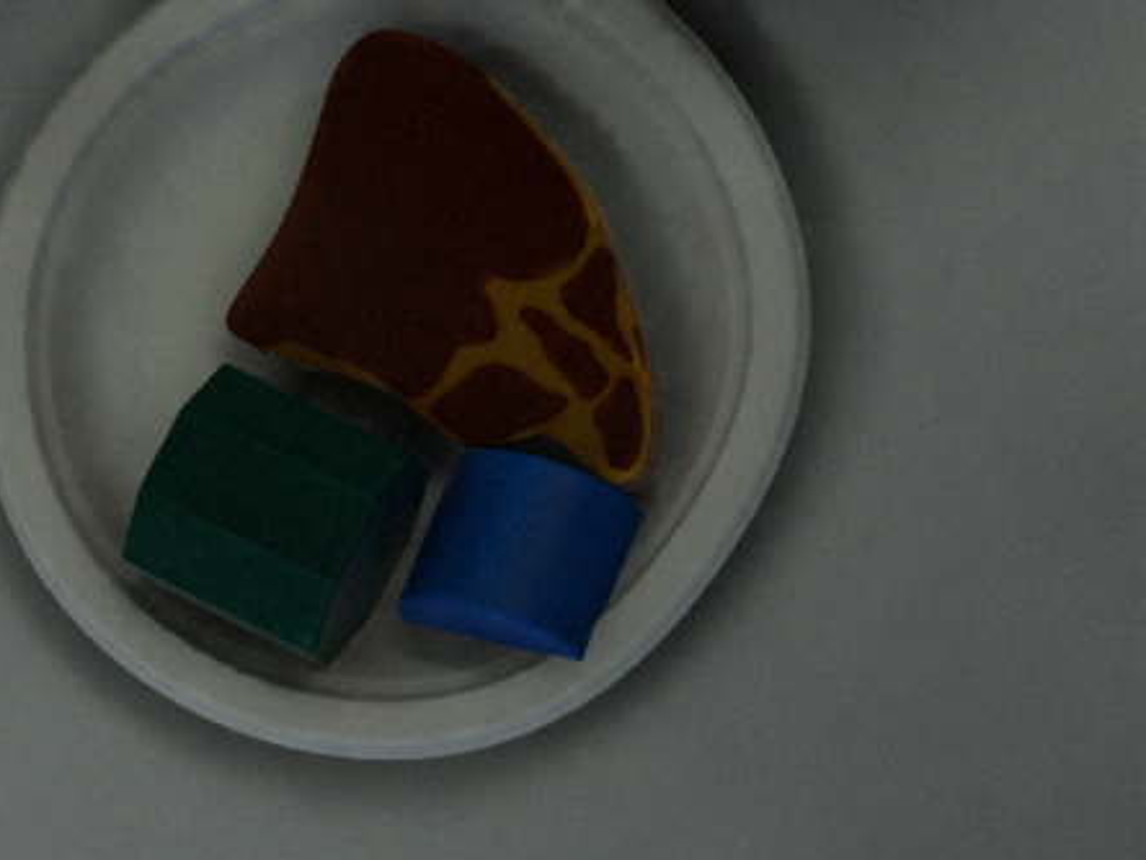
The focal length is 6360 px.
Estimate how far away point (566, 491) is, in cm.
112.0
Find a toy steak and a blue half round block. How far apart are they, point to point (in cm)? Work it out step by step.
Toy steak: at (367, 264), depth ≈ 114.2 cm
Blue half round block: at (532, 533), depth ≈ 111.8 cm
Difference across the image ≈ 5.6 cm
Depth difference = 114.2 - 111.8 = 2.4 cm
Total distance = sqrt(difference across the image^2 + depth difference^2) = sqrt(5.6^2 + 2.4^2) = 6.1 cm
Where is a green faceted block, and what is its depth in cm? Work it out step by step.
Position in the image: (220, 517)
Edges: (223, 617), (326, 411)
Size in the image = sqrt((326 - 223)^2 + (617 - 411)^2) = 230 px
Actual size ≈ 4.1 cm
Depth = focal length * actual size / size in the image = 6360 * 4.1 / 230 = 113.4 cm
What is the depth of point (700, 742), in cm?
113.4
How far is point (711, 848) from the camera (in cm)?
113.0
